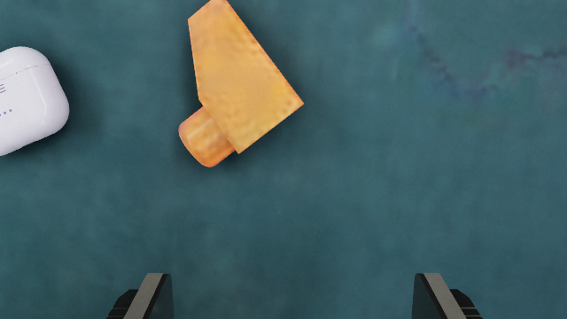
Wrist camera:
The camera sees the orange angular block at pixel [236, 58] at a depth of 237 mm.
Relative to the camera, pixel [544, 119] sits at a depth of 266 mm.
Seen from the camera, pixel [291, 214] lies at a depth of 276 mm.
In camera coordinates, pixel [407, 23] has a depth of 263 mm.
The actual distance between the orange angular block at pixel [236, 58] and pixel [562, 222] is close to 186 mm.
